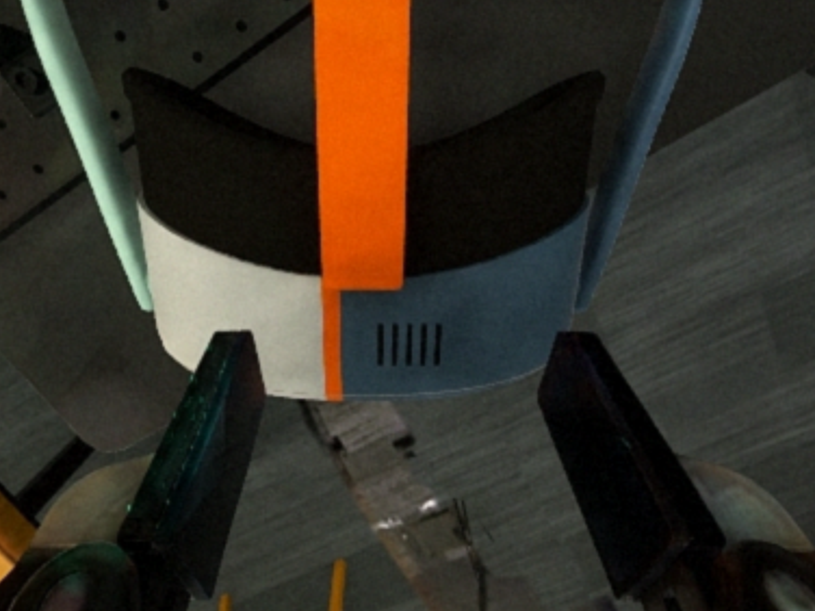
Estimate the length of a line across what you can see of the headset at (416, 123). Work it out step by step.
Physical size ≈ 19.1 cm
Edges: (67, 123), (658, 123)
Size in pixels = 658 − 67 = 591 px
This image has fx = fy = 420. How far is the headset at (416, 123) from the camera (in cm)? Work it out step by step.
Depth = focal length × physical size / size in pixels = 420 × 19.1 / 591 = 13.6 cm
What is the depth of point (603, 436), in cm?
6.6
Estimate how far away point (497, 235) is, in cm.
13.8
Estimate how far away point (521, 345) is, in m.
0.150
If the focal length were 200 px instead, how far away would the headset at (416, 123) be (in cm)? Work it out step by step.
Depth = focal length × physical size / size in pixels = 200 × 19.1 / 591 = 6.5 cm
